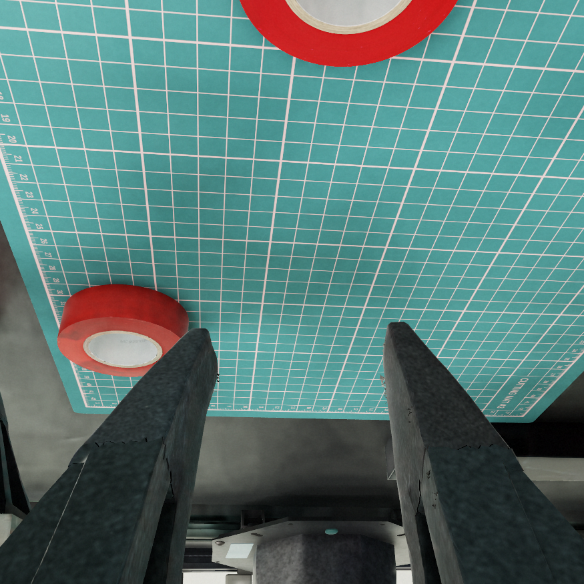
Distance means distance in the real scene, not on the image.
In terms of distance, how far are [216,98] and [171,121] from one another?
0.019m

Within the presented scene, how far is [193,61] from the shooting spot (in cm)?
22.5

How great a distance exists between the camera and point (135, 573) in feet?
0.310

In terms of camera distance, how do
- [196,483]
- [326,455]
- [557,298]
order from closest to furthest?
[557,298], [326,455], [196,483]

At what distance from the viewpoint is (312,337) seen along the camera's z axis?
0.377 metres

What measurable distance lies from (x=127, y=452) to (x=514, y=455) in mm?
56

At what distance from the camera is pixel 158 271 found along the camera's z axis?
323 mm

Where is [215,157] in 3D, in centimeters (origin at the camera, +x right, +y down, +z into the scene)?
(-2.8, -4.9, 26.2)

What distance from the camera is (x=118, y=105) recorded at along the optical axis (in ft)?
0.788

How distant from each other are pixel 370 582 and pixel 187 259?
408 mm

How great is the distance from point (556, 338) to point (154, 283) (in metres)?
0.212

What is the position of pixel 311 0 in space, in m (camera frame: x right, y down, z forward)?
(0.005, -0.078, 0.193)

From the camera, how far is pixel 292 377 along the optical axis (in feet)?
1.369

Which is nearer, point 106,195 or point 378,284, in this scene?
point 106,195

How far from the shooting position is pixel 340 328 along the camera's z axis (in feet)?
1.212

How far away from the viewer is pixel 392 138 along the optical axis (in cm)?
25.5

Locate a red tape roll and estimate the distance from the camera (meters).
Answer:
[109, 334], 0.364 meters

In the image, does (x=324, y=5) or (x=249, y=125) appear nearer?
(x=324, y=5)
